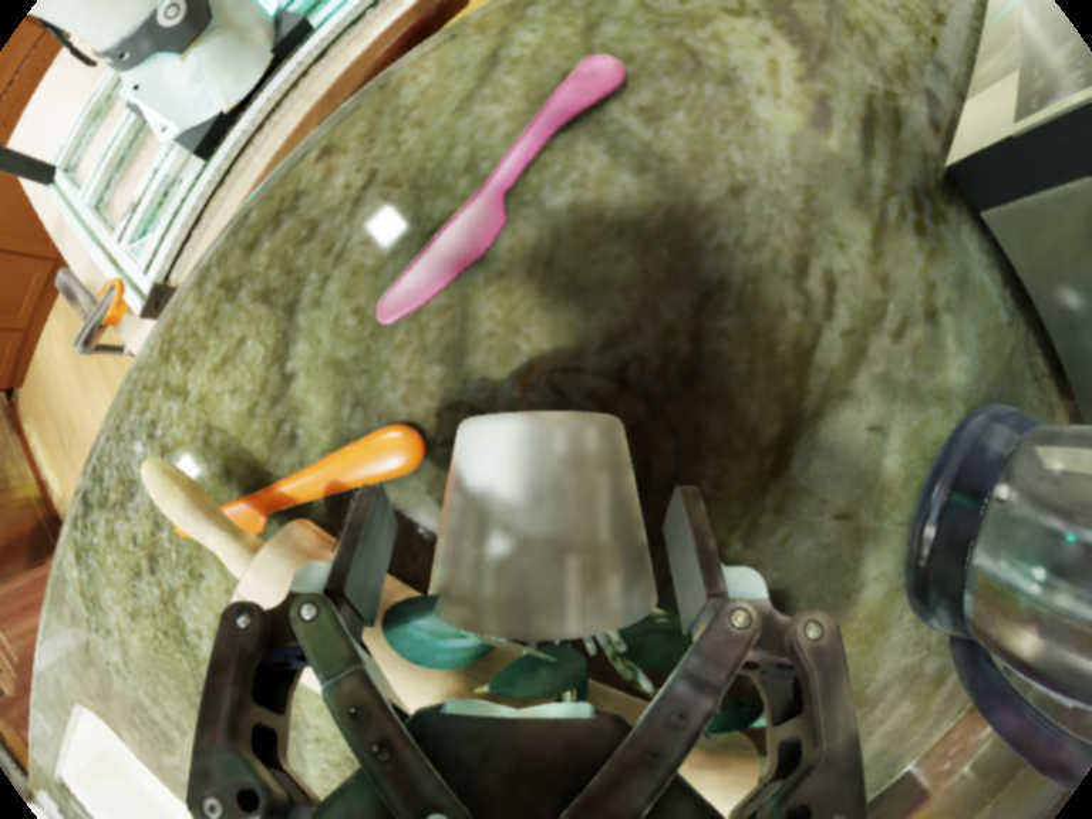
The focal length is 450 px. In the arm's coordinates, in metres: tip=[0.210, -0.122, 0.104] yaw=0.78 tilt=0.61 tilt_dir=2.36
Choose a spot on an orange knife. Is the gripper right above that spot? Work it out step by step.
Orange knife: pixel (393, 458)
Spot straight below the gripper: (533, 448)
Gap right in the image: about -0.060 m
Gap up in the image: about -0.004 m
Image right, in the arm's axes = (cos(yaw), sin(yaw)) = (cos(0.78), sin(0.78)) = (0.711, 0.703)
Image up, in the arm's axes = (-sin(yaw), cos(yaw)) = (-0.703, 0.711)
Move = gap right * image right + gap up * image up = -0.060 * (0.711, 0.703) + (-0.004) * (-0.703, 0.711) = (-0.040, -0.045) m
Target = tip + move = (0.210, -0.122) + (-0.040, -0.045) = (0.170, -0.167) m
Distance to move = sqrt((-0.040)^2 + (-0.045)^2) = 0.060 m
Lined up (within 0.02 m)? 0.060 >= 0.02, so no
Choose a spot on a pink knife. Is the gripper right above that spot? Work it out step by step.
Pink knife: pixel (482, 232)
Spot straight below the gripper: (533, 448)
Gap right in the image: about -0.022 m
Gap up in the image: about 0.093 m
Image right, in the arm's axes = (cos(yaw), sin(yaw)) = (cos(0.78), sin(0.78)) = (0.711, 0.703)
Image up, in the arm's axes = (-sin(yaw), cos(yaw)) = (-0.703, 0.711)
Move = gap right * image right + gap up * image up = -0.022 * (0.711, 0.703) + 0.093 * (-0.703, 0.711) = (-0.081, 0.051) m
Target = tip + move = (0.210, -0.122) + (-0.081, 0.051) = (0.129, -0.071) m
Distance to move = sqrt((-0.081)^2 + 0.051^2) = 0.096 m
Lined up (within 0.02 m)? 0.096 >= 0.02, so no
